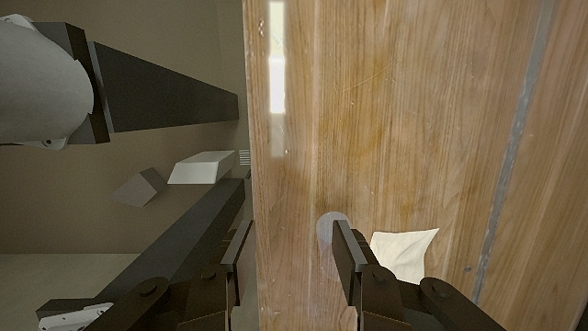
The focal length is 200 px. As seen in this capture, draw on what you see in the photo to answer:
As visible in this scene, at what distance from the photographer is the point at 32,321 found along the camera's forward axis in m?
0.939

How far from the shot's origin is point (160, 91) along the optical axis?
0.467 meters

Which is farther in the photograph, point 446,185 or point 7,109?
point 446,185

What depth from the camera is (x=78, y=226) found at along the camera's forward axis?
133.8 cm

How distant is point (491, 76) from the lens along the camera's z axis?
0.330 m

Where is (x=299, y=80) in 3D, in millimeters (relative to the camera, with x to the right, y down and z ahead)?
(10, -138, 326)

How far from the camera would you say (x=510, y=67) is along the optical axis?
0.327 meters

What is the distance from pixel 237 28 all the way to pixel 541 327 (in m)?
1.534

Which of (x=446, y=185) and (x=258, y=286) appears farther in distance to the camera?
(x=258, y=286)

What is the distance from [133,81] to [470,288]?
81.4 centimetres

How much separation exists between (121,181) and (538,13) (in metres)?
1.778

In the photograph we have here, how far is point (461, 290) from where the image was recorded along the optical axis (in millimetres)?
436

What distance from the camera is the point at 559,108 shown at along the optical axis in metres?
0.344

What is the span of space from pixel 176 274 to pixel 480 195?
70.9cm

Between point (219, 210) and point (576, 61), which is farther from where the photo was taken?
point (219, 210)

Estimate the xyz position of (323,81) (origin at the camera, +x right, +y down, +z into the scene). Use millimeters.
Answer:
(49, -137, 327)

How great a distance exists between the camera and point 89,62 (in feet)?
1.025

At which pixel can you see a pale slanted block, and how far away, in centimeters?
(205, 165), 93.1 centimeters
